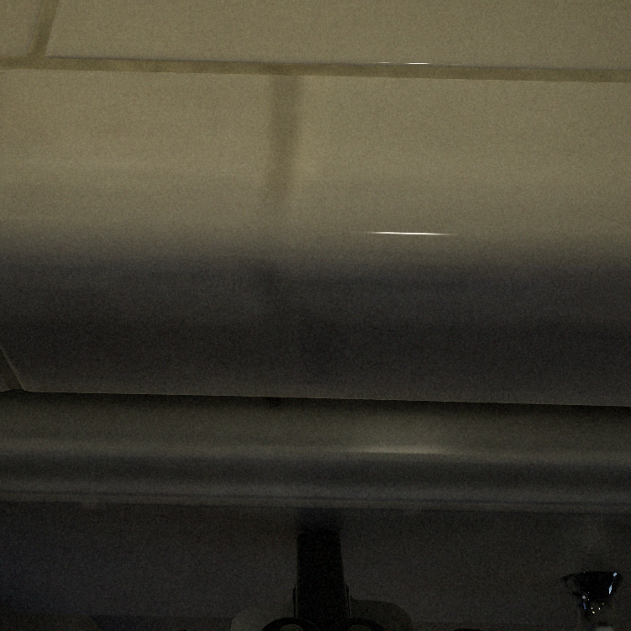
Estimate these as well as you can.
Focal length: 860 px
how do i move the hand so it points straight at the point at column 529, row 596, left/right and up/down
Report lengths in millimeters. Positive means right and down.
=> (64, 35)
By how much, and which way, is the point at column 119, row 549 off to the side of the gripper? Report lengths in millimeters. Use signs: + is right.
=> -49
Would you need to slide right to line up with the point at column 141, row 561? True or false?
=> False
How far away along the pointing direction is the point at column 141, row 561 from the gripper fingertips? Report lengths in millimeters.
=> 21
How far away from the viewer does the point at column 119, row 549 sit? Report lengths in millimeters.
=> 217
